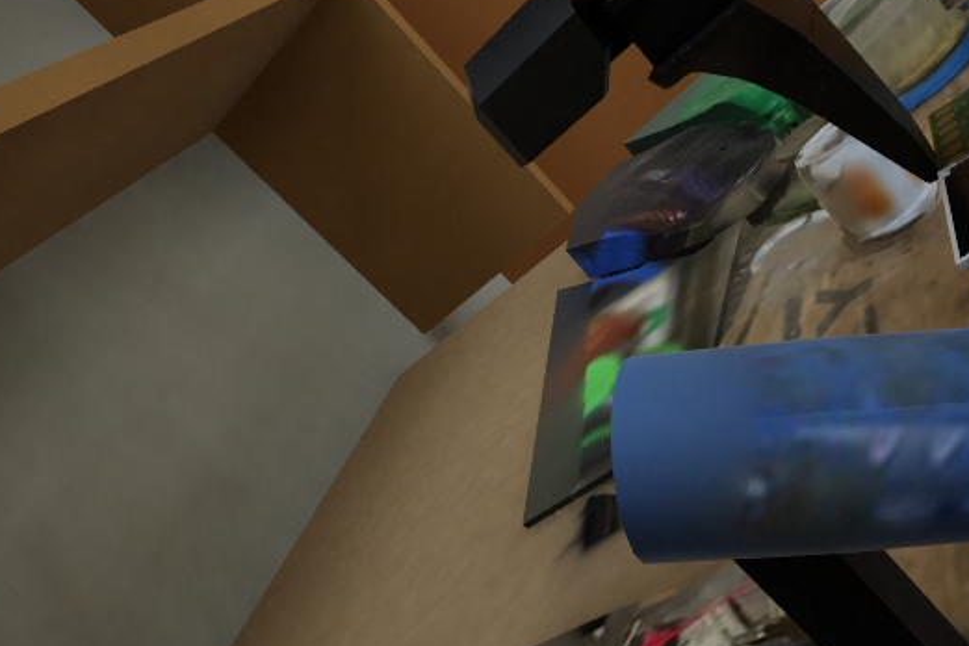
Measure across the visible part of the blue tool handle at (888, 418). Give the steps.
True size: about 2.8 cm
Opposite edges: (882, 332), (899, 547)
Size in pixels = sqrt((899 - 882)^2 + (547 - 332)^2) = 216 px
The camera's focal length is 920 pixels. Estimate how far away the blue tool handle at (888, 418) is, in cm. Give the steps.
Depth = focal length * true size / size in pixels = 920 * 2.8 / 216 = 11.9 cm
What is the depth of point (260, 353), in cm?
72.5
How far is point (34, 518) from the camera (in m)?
0.530
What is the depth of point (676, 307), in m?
0.425
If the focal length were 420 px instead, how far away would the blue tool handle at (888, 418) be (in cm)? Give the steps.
Depth = focal length * true size / size in pixels = 420 * 2.8 / 216 = 5.4 cm
